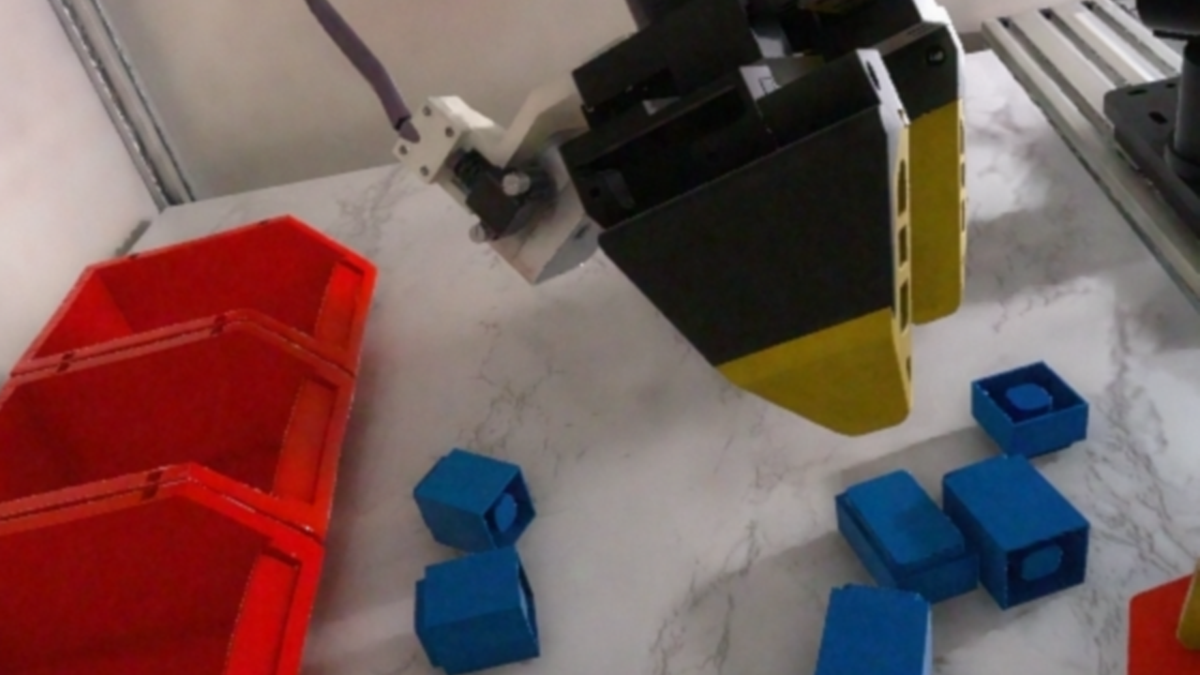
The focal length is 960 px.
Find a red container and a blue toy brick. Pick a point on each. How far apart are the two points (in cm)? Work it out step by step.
Red container: at (318, 286), depth ≈ 62.2 cm
Blue toy brick: at (489, 613), depth ≈ 36.4 cm
Gap in the image plane ≈ 17.7 cm
Depth gap = 62.2 - 36.4 = 25.8 cm
Total distance = √(gap in the image plane² + depth gap²) = √(17.7² + 25.8²) = 31.3 cm
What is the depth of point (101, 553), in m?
0.410
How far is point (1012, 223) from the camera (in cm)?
53.3
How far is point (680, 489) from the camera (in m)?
0.434
